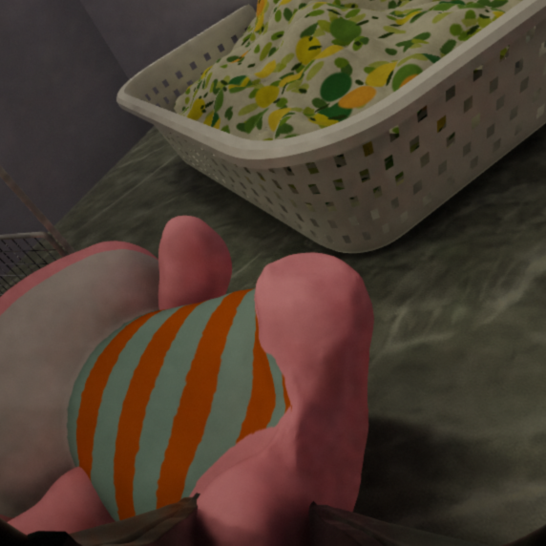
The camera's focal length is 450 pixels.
[request] How far the fingers are from the white plastic basket at (513, 103) in meters?
[reply] Approximately 0.239 m
